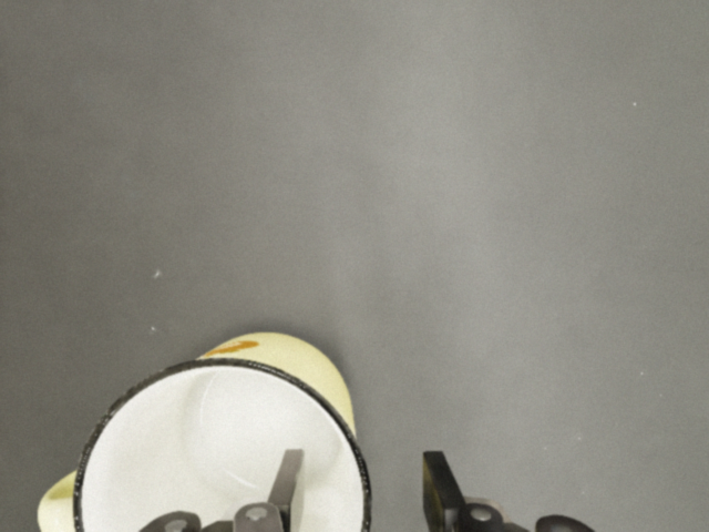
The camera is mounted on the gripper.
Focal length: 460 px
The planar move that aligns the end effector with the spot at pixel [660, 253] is 15cm right and 8cm up.
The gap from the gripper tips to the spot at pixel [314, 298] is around 9cm.
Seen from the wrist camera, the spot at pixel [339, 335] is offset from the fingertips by 1cm left.
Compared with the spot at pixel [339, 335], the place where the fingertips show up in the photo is lower.
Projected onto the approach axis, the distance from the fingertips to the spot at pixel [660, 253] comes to 7cm.
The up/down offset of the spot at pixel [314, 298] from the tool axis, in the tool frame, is 6cm up.
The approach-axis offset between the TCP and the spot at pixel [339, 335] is 7cm.
